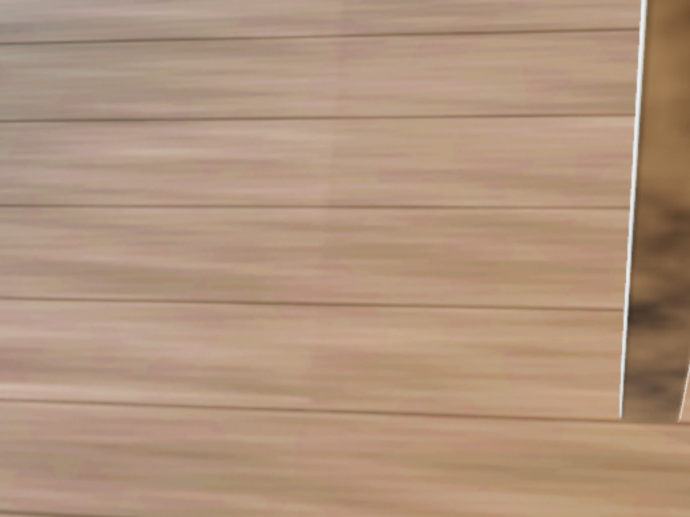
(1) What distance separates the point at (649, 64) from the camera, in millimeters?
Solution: It's roughly 514 millimeters from the lens.
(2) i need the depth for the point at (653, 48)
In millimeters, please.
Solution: That's 503 millimeters.
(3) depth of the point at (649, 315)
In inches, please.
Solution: Looks like 28.8 inches.
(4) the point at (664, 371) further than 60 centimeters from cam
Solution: Yes.
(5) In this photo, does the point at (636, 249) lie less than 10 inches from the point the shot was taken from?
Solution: No.
